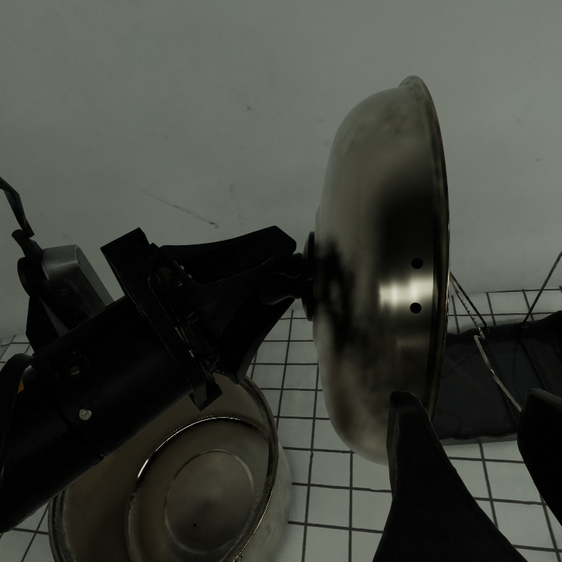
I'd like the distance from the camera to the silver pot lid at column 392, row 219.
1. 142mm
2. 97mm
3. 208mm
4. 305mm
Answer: 1
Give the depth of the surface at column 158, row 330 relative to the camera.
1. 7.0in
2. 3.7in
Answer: 1
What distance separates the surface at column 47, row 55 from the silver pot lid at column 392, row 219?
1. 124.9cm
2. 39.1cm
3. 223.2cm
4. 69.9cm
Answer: 2
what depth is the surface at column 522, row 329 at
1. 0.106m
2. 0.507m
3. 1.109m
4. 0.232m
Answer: 2
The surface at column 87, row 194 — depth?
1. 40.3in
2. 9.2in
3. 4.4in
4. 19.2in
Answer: 4
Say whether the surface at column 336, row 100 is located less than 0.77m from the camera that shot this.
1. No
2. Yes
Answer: 2
